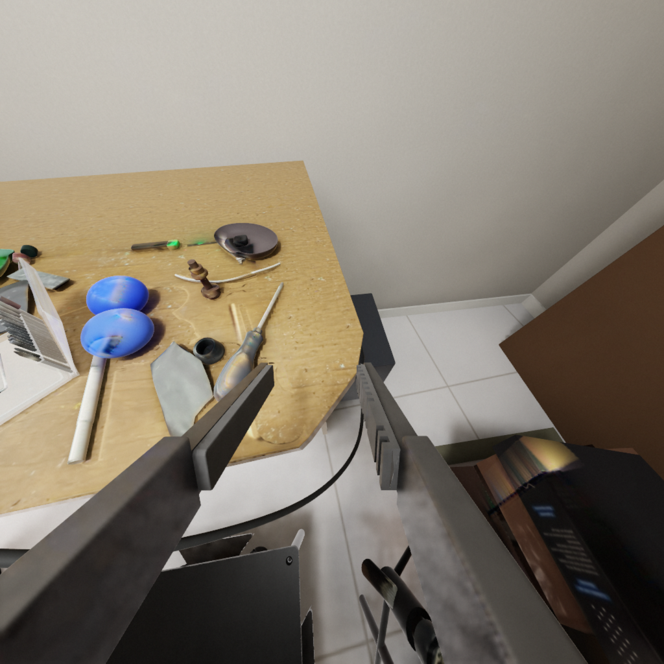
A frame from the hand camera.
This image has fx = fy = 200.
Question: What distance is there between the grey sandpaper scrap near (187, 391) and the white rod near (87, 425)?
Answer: Around 68 mm.

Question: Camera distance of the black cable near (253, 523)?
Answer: Its depth is about 217 mm.

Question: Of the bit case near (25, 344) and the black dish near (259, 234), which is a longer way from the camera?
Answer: The black dish, by depth.

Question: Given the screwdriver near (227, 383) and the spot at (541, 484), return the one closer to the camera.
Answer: Going with the screwdriver near (227, 383).

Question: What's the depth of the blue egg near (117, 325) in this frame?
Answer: I'd say 165 mm.

